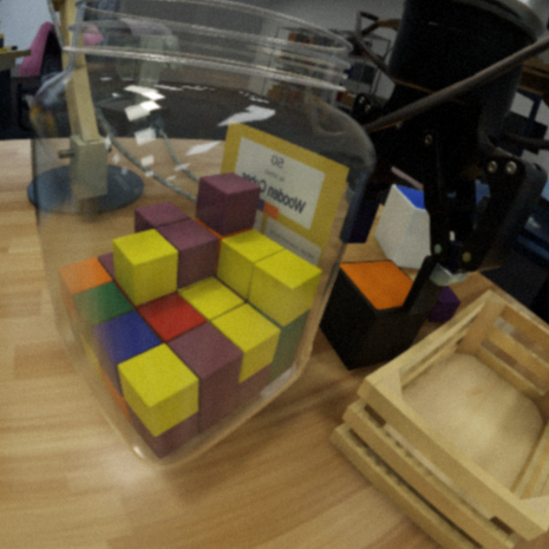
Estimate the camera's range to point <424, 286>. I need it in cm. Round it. About 18 cm.
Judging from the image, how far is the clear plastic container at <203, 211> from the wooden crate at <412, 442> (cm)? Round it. Looks like 13 cm.
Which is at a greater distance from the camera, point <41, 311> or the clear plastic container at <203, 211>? I think point <41, 311>.
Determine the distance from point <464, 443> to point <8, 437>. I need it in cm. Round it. My estimate is 26 cm.
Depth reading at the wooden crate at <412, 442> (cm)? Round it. 13 cm.
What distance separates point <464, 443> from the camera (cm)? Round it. It's about 18 cm away.
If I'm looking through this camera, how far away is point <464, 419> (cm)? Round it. Around 19 cm.
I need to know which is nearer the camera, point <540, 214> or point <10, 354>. Point <10, 354> is in front.
